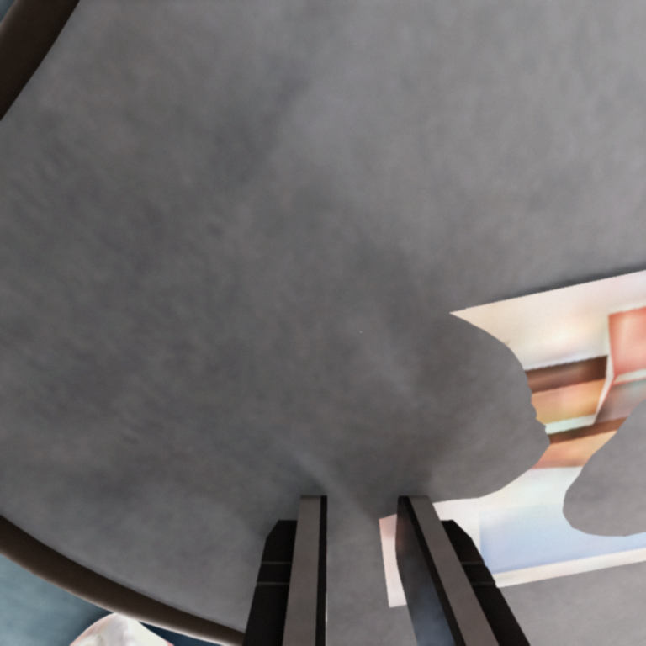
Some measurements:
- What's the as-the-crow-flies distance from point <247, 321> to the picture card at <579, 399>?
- 8.2 cm
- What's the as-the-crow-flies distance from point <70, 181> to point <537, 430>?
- 11.4 cm
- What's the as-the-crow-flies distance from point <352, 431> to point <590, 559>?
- 9.1 cm
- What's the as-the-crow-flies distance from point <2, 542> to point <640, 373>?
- 14.9 cm
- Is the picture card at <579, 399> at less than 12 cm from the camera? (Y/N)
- Y
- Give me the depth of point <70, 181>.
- 5.4 cm
